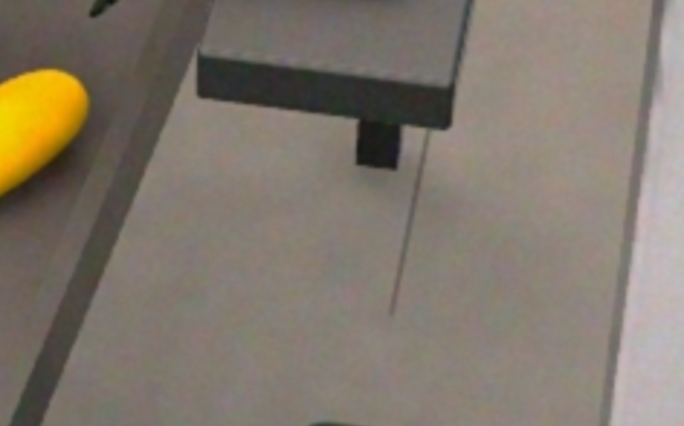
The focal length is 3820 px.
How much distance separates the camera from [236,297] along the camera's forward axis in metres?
3.432

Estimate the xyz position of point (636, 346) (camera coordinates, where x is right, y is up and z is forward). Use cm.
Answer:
(18.5, -8.4, 241.1)

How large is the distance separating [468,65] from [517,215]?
0.719 feet

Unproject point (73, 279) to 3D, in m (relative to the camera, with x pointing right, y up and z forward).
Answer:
(-0.157, -0.039, 2.235)

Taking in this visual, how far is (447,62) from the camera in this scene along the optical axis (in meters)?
1.973

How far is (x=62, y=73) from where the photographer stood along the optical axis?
2.335 meters

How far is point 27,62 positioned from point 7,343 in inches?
10.10

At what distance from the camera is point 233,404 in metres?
3.331

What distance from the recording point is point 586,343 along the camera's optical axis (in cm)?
340.9

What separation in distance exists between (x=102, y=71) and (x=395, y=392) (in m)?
0.990

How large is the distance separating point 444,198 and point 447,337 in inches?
7.33

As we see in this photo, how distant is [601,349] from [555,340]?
42 mm

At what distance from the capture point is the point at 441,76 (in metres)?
1.964

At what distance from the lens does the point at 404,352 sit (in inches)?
133.45

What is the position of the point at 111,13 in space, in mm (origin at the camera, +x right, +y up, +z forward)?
(-148, 129, 2457)

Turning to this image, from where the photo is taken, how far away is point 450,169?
11.730 ft

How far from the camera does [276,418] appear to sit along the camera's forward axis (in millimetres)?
3320
